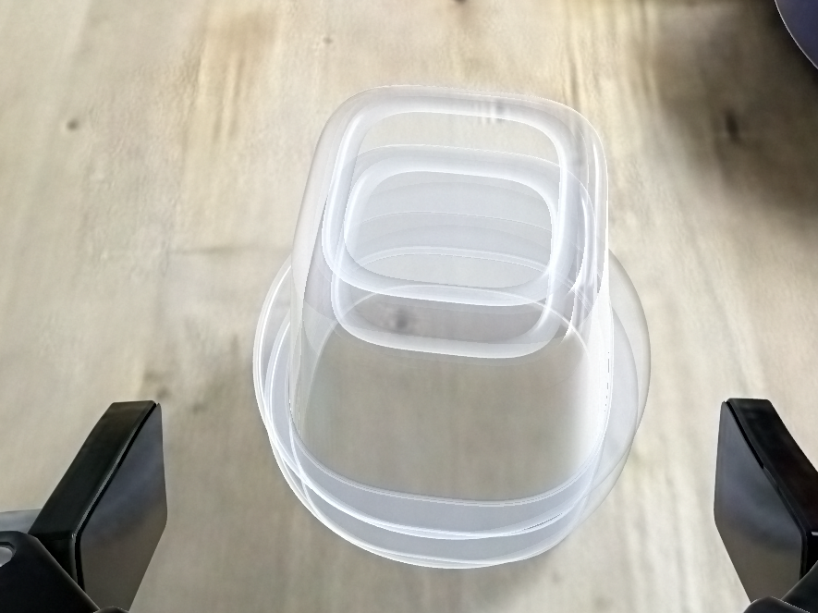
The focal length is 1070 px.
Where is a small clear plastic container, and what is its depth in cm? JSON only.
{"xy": [472, 202], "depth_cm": 16.3}
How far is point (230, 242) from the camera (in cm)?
25.5
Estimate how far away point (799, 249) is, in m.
0.253
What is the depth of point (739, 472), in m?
0.152
